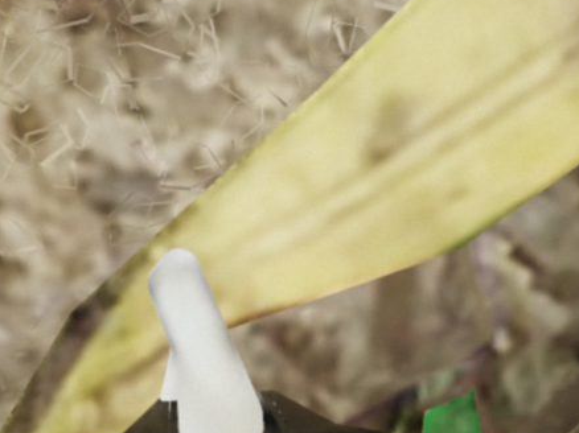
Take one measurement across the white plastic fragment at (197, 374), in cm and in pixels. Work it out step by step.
Real span ≈ 1.3 cm
Edge pixels: (162, 383), (243, 364)
Span in the image = sqrt((243 - 162)^2 + (383 - 364)^2) = 83 px
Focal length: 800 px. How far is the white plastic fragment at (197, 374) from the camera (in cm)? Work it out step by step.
Depth = focal length * real span / span in the image = 800 * 1.3 / 83 = 12.5 cm
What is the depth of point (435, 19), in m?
0.18
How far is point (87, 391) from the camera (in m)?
0.19
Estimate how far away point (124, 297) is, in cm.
19.1
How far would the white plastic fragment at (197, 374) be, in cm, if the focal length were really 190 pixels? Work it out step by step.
Depth = focal length * real span / span in the image = 190 * 1.3 / 83 = 3.0 cm
